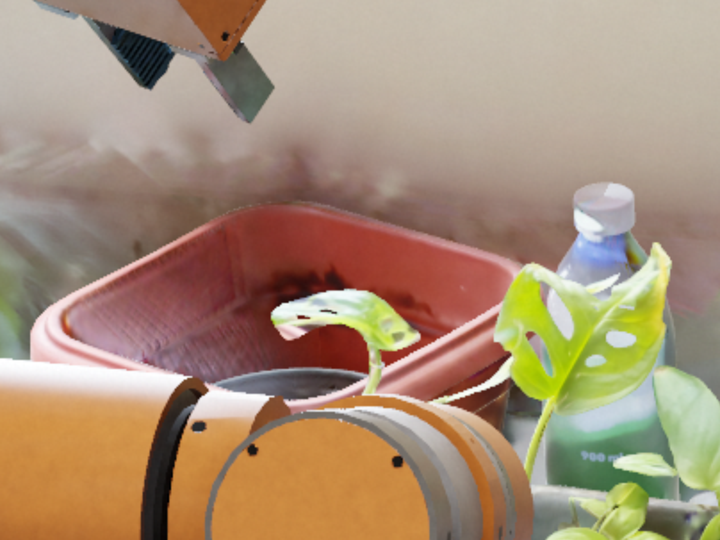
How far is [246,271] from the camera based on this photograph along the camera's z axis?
2.081 m

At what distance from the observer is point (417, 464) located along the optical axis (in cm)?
112.3

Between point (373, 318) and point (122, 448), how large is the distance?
1.796 feet

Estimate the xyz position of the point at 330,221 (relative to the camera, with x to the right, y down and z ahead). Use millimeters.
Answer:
(-16, -27, 2061)

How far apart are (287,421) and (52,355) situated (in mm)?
816

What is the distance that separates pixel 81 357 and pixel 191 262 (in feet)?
0.457

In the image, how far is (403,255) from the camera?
2.032 m

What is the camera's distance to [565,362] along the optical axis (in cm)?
162.7

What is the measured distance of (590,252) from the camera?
1.938 m

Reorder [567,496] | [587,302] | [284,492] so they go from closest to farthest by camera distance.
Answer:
1. [284,492]
2. [587,302]
3. [567,496]

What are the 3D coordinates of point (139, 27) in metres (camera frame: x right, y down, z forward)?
(-0.106, -0.116, 1.772)

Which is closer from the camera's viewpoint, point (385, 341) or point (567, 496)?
point (385, 341)

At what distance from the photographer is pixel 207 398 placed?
47.13 inches

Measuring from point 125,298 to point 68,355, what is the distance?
0.089 m

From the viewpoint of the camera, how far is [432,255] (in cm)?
201.7

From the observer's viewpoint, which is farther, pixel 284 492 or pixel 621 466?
pixel 621 466

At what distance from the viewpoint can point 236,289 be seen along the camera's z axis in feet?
6.821

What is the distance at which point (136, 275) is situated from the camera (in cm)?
201.6

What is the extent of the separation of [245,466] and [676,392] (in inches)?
23.92

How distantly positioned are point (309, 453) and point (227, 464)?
0.087 feet

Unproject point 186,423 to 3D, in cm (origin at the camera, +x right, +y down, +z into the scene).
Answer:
(-5.6, 5.0, 119.8)

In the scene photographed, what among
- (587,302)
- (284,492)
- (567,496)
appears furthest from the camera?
(567,496)

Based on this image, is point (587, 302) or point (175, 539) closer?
point (175, 539)
